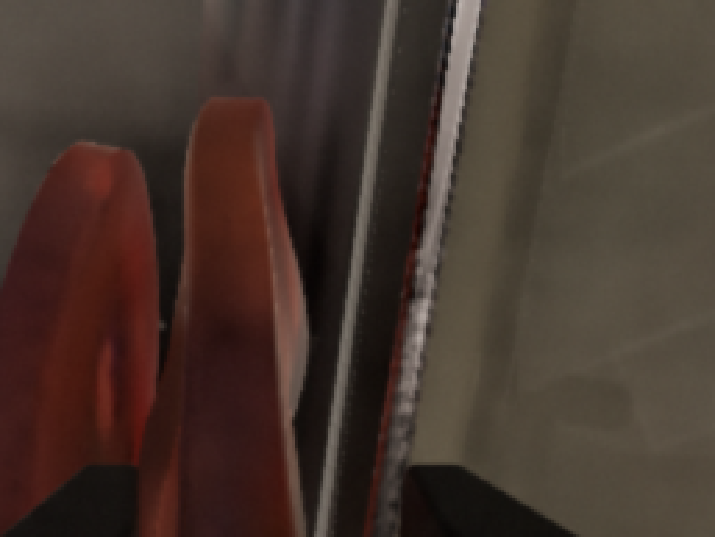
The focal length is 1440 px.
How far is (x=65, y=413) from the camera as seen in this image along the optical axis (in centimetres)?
13.4

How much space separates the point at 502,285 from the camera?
16.2 centimetres

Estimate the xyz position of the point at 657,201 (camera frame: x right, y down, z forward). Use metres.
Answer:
(0.032, -0.007, 0.160)

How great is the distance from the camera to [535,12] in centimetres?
14.7

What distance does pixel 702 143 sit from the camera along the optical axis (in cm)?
15.7

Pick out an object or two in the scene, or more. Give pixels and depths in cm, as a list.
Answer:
- red tomato slice (212, 460): 10.8 cm

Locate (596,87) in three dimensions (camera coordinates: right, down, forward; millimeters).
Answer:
(24, -18, 155)

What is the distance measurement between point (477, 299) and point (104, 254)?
0.133 feet

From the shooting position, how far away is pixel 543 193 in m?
0.159

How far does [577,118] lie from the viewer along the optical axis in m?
0.157

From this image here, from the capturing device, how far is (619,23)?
153 millimetres

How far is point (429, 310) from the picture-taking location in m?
0.138
